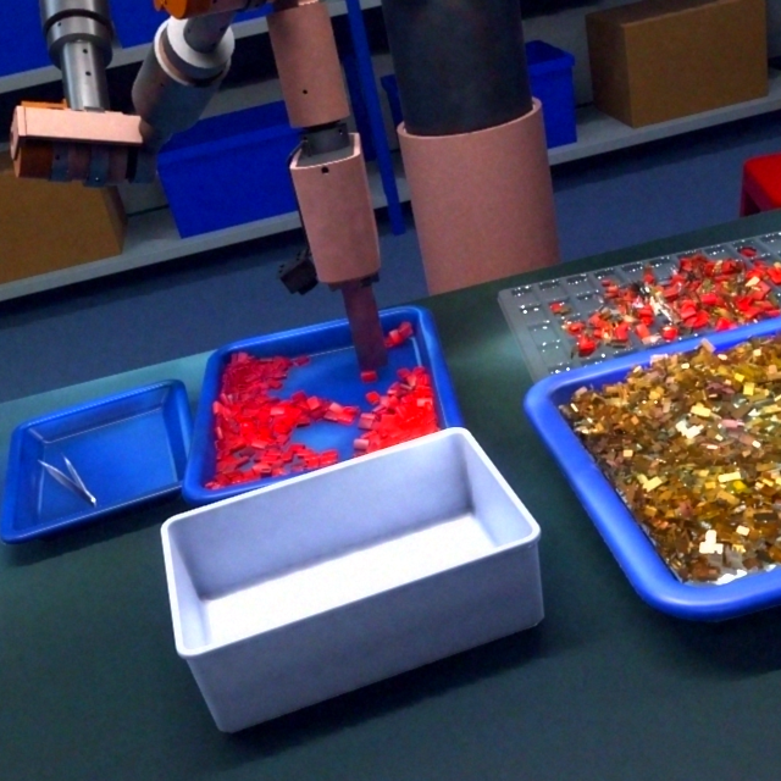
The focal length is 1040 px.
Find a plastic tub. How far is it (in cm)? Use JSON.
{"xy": [424, 519], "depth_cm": 64.1}
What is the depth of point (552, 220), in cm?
128.0
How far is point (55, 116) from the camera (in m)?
0.901
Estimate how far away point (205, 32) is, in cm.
74.9
